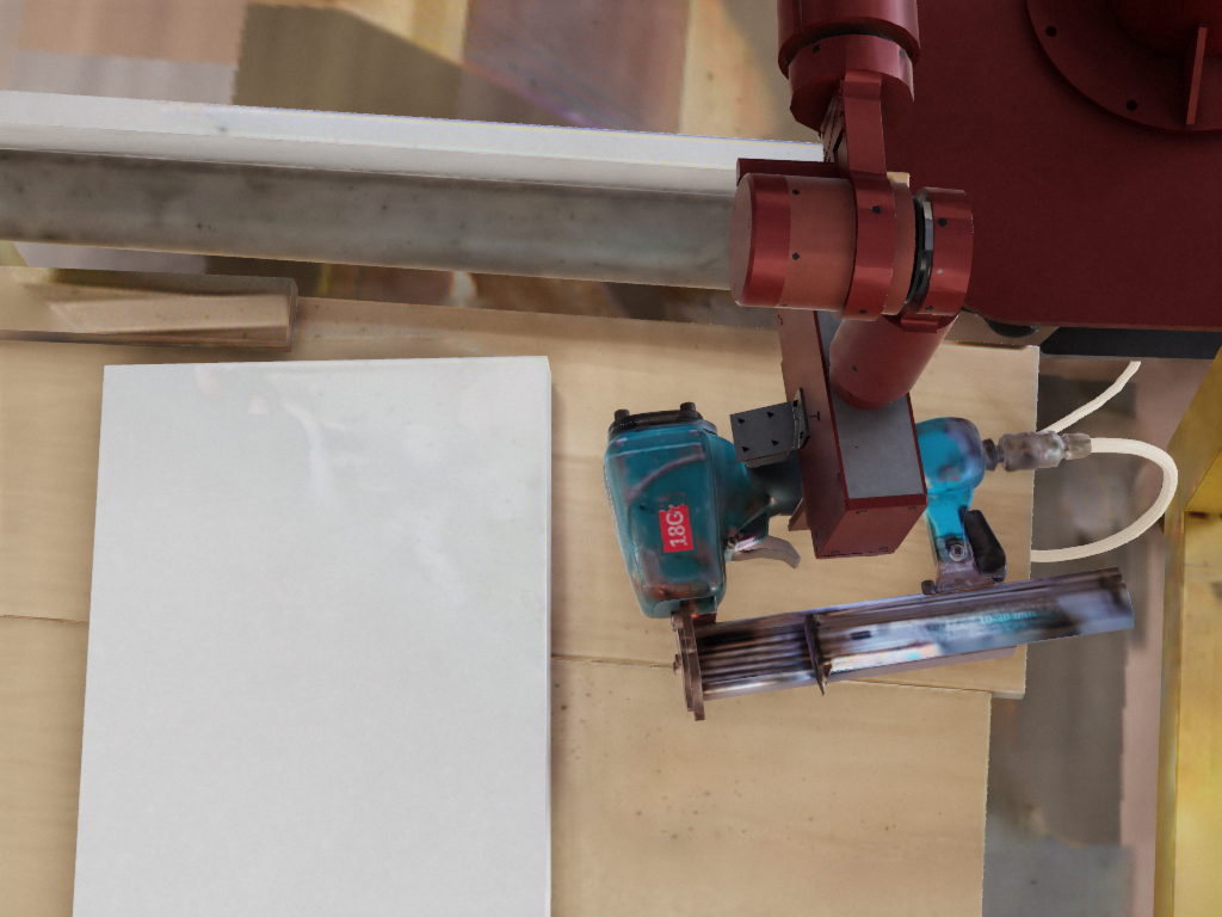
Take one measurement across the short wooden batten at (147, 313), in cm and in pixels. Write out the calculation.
True span ~ 4.4 cm
Opposite edges: (146, 346), (149, 272)
Apparent span = sqrt((149 - 146)**2 + (346 - 272)**2) = 74 px
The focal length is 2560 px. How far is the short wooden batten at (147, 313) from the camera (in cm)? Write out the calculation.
Distance from the camera = focal length * true span / apparent span = 2560 * 4.4 / 74 = 152.2 cm
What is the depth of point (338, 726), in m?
1.423
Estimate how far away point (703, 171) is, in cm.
142.1
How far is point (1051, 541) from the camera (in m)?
2.117
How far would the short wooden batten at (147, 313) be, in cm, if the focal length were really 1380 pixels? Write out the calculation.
Distance from the camera = focal length * true span / apparent span = 1380 * 4.4 / 74 = 82.1 cm
